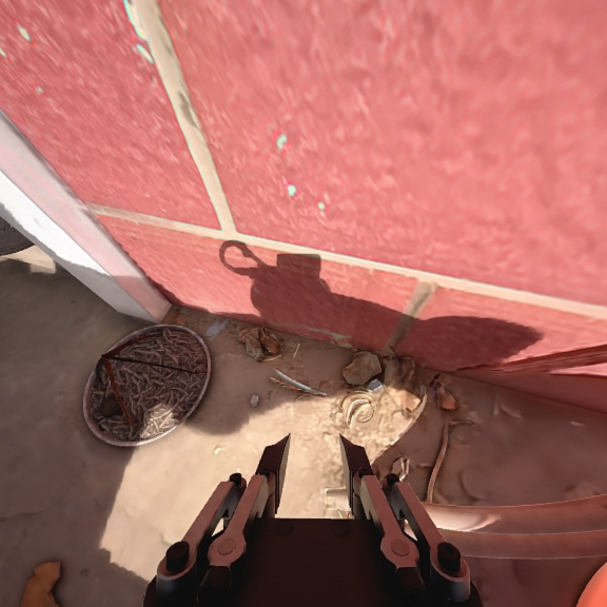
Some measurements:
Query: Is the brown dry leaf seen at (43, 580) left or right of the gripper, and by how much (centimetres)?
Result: 26.7 cm left, approximately.
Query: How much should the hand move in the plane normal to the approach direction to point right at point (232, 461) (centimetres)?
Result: You'd move 10.0 cm left and 8.6 cm down.
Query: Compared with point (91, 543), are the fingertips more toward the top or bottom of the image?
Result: The fingertips are closer to the top edge than point (91, 543).
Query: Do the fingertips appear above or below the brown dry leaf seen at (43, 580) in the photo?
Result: The fingertips appear above the brown dry leaf seen at (43, 580) in the photo.
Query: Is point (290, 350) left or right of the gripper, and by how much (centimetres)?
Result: 3.7 cm left, approximately.
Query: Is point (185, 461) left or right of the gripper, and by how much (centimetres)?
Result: 15.5 cm left, approximately.
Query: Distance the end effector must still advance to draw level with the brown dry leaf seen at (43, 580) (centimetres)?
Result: Still 7.5 cm.
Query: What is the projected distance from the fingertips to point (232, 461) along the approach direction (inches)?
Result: Point (232, 461) is 5.0 in ahead.
